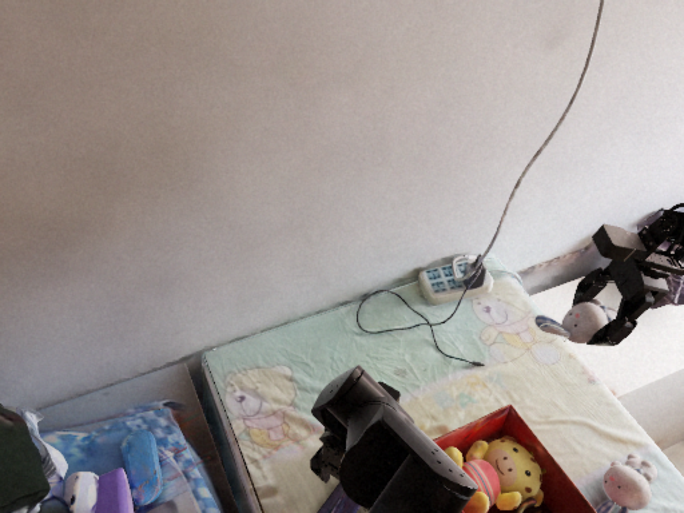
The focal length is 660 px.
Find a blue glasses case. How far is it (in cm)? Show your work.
Pixel: (144, 473)
Edges: (127, 471), (158, 463)
Size in pixels = √((158 - 127)² + (471 - 463)²) = 32 px
Real size ≈ 5.8 cm
Distance from the camera = focal length · real size / size in pixels = 660 · 5.8 / 32 = 119.6 cm
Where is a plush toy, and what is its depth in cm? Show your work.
Pixel: (573, 323)
Edges: (573, 305), (584, 344)
Size in pixels = √((584 - 573)² + (344 - 305)²) = 41 px
Real size ≈ 7.0 cm
Distance from the camera = focal length · real size / size in pixels = 660 · 7.0 / 41 = 112.7 cm
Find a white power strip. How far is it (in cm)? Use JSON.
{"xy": [442, 285], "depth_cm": 155.7}
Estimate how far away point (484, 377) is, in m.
1.420
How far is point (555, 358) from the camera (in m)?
1.460
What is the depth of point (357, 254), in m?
1.478
